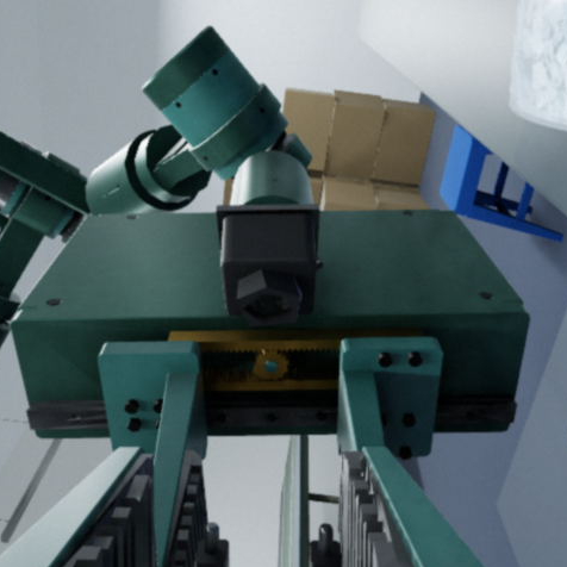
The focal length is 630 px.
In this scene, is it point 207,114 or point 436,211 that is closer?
point 436,211

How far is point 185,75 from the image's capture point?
1.098 ft

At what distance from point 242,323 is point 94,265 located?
6.3 centimetres

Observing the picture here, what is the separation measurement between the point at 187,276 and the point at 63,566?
14.3 cm

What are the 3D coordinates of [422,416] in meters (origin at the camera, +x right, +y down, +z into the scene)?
(0.039, 0.038, 0.179)

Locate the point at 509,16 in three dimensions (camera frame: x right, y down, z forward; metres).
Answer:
(0.385, -0.456, 1.076)

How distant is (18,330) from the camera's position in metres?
0.18

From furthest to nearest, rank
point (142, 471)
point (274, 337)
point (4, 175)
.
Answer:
point (4, 175) → point (274, 337) → point (142, 471)

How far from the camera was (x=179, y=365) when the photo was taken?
0.557ft

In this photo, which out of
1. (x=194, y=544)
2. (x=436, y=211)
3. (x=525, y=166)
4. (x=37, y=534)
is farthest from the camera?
(x=525, y=166)

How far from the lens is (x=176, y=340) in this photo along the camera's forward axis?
6.95 inches

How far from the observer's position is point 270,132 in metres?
0.35

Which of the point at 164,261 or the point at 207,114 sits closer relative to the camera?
the point at 164,261

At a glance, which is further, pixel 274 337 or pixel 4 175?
pixel 4 175

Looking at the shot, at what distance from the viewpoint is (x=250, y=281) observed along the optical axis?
0.515 ft

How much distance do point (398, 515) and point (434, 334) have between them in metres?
0.11

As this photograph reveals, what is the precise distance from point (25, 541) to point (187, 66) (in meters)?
0.30

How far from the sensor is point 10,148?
20.27 inches

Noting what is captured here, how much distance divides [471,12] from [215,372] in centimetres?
134.2

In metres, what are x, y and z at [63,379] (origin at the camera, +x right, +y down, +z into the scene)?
(-0.066, 0.029, 0.188)

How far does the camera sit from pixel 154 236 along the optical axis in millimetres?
234

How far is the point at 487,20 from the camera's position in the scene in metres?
1.20

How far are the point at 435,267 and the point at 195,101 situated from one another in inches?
7.45
